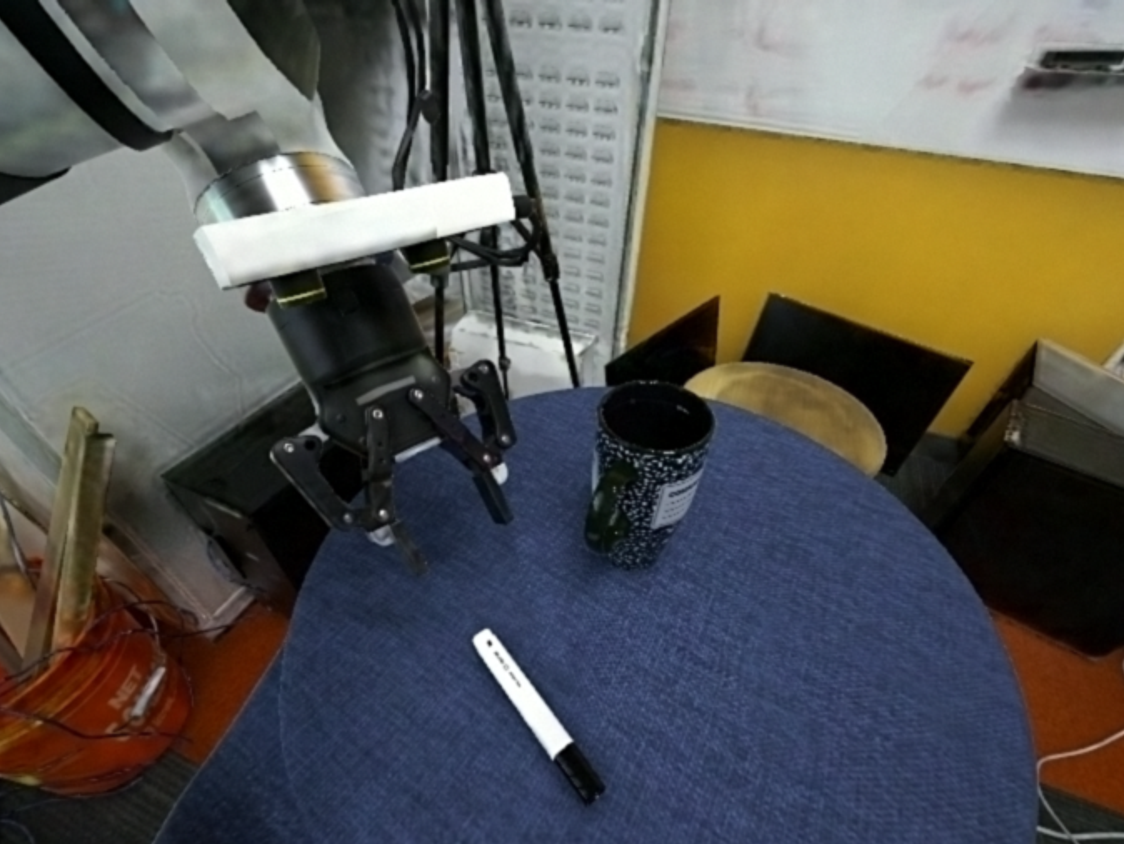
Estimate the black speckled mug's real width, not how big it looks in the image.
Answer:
About 82 mm.
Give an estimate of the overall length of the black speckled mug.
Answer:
About 165 mm.
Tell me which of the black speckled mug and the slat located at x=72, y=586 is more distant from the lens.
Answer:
The slat.
